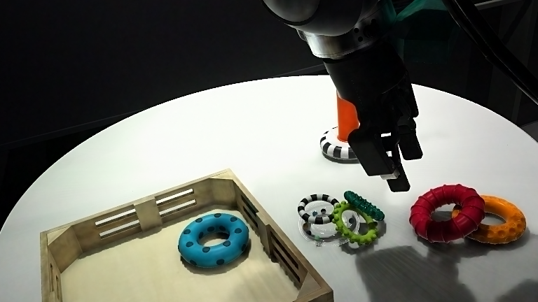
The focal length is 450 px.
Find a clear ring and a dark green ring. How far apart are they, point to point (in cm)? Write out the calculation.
Clear ring: at (307, 232), depth ≈ 60.0 cm
Dark green ring: at (366, 209), depth ≈ 59.5 cm
Gap in the image plane ≈ 8.4 cm
Depth gap = 60.0 - 59.5 = 0.5 cm
Distance = √(gap in the image plane² + depth gap²) = √(8.4² + 0.5²) = 8.4 cm
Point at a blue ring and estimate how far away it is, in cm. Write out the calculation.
Position in the image: (202, 228)
Opposite edges: (179, 251), (248, 228)
Apparent span = √((248 - 179)² + (251 - 228)²) = 73 px
Actual span ≈ 9.7 cm
Depth = focal length × actual span / apparent span = 450 × 9.7 / 73 = 59.8 cm
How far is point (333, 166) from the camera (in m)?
0.771
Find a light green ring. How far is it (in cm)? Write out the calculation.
Position in the image: (338, 212)
Opposite edges: (333, 211), (374, 240)
Apparent span = √((374 - 333)² + (240 - 211)²) = 50 px
Actual span ≈ 6.6 cm
Depth = focal length × actual span / apparent span = 450 × 6.6 / 50 = 59.4 cm
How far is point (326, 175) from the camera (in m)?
0.751
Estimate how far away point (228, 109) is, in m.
1.047
